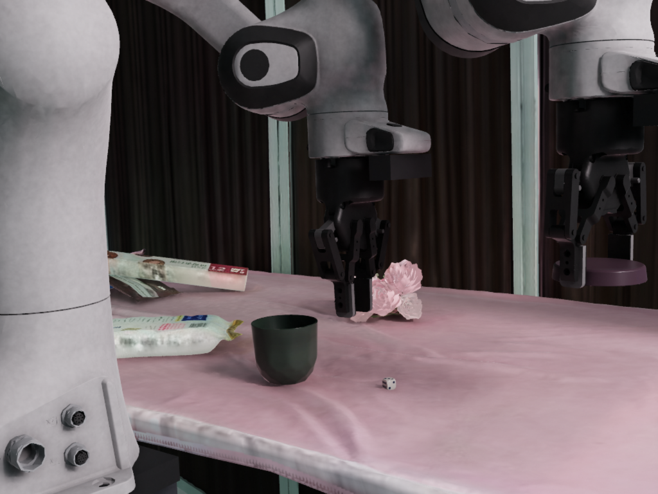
The camera is separated from the surface at column 438, row 149 by 153.2 cm.
The camera is separated from the surface at column 56, row 369 by 61.1 cm.
Along the camera's viewing axis, the surface at column 51, row 289 is 60.9 cm out.
